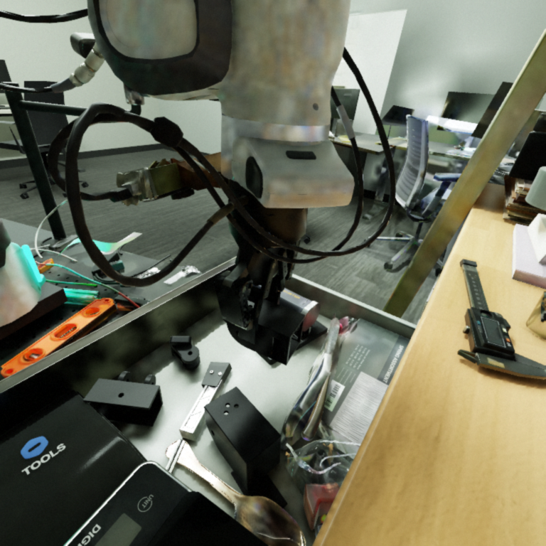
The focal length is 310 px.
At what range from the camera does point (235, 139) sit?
0.731 ft

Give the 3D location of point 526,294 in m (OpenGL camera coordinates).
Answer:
(0.312, -0.027, -0.376)

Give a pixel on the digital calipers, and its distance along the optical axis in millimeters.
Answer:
(490, 349), 270 millimeters

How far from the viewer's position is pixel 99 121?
0.154 meters

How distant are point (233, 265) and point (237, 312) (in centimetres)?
27.5

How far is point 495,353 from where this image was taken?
26.8 centimetres

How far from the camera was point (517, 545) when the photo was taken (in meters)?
0.162

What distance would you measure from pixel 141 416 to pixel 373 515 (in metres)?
0.291

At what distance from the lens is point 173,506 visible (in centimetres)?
26.1

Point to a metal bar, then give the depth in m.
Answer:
(218,369), 0.418 m

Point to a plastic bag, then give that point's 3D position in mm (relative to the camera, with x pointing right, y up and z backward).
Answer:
[303,409], at (35, -153, -341)

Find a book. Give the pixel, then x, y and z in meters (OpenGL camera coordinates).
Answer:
[530,274], at (0.332, -0.001, -0.394)

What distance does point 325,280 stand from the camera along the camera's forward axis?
2.144 meters

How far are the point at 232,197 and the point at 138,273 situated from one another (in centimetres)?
54.0

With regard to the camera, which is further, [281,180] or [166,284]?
[166,284]

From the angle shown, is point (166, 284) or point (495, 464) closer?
point (495, 464)

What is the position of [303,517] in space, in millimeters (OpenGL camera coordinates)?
(30, -234, -292)

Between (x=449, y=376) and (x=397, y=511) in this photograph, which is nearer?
(x=397, y=511)

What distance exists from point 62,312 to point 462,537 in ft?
2.075

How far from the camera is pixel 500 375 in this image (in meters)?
0.262

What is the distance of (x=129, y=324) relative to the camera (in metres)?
0.402

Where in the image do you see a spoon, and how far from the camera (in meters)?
[254, 509], 0.290 meters
